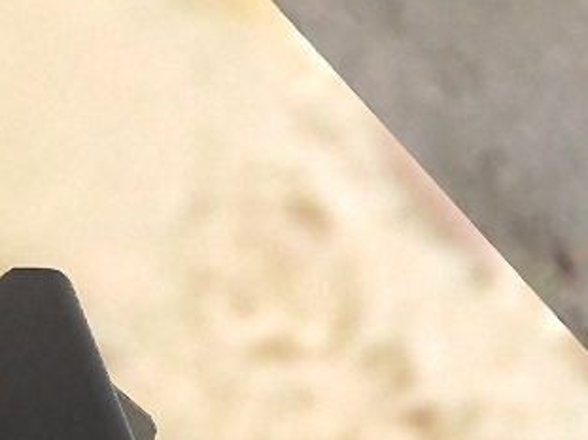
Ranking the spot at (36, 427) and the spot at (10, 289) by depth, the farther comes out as the spot at (10, 289).
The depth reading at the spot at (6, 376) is 7 centimeters.
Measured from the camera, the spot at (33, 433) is 6 centimeters away.
